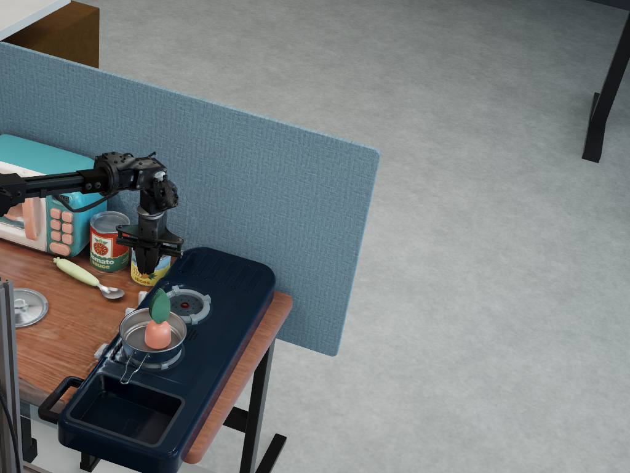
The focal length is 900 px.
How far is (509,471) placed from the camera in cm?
223.8

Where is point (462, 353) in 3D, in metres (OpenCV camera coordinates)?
(0.421, 0.335, 2.579)

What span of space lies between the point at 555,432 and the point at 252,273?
120.7 cm

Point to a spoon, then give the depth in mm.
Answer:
[63,264], 1523 mm

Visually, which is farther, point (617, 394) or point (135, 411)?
point (617, 394)

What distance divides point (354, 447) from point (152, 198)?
1.169 meters

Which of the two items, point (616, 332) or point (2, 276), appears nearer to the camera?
point (2, 276)

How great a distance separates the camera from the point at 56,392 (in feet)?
4.139

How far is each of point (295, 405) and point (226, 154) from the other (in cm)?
101.5

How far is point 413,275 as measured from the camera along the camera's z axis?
2856mm

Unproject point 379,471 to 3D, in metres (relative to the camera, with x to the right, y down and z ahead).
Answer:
(0.157, 0.566, 2.177)

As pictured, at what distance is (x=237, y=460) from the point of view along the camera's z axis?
2.139 metres

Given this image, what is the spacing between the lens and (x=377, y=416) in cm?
232.6

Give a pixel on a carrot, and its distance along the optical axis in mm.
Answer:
[160, 299], 1302 mm

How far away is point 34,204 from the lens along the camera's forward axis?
152.5 centimetres

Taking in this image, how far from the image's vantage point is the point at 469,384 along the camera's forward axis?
247.9 cm

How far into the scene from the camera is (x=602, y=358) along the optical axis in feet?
8.713

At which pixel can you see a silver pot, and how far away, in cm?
(130, 326), 135.5 cm

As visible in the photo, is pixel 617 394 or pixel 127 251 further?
pixel 617 394

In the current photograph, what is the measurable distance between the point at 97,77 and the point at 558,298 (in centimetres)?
185.0
